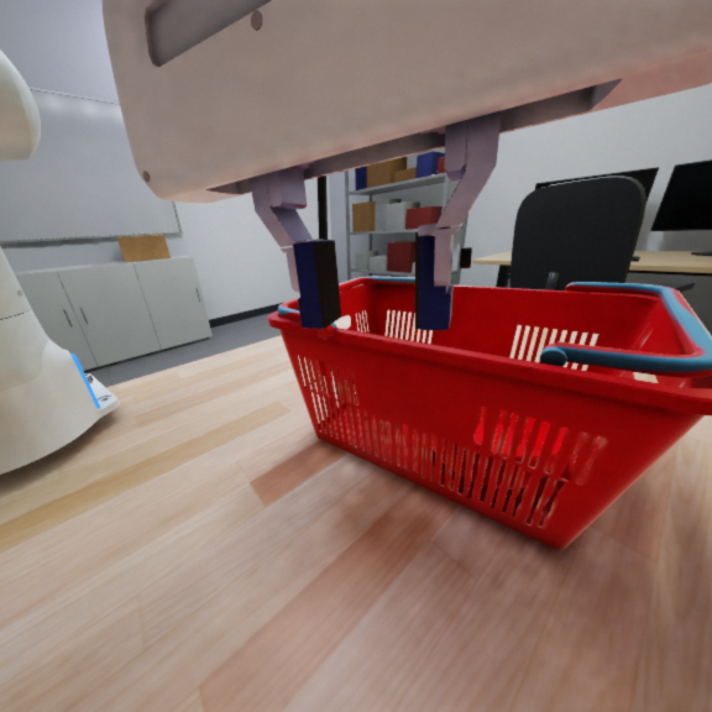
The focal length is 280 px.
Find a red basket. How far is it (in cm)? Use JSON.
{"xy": [409, 376], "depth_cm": 20.0}
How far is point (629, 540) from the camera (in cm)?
20.2
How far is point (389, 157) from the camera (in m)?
0.11
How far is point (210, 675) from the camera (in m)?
0.15
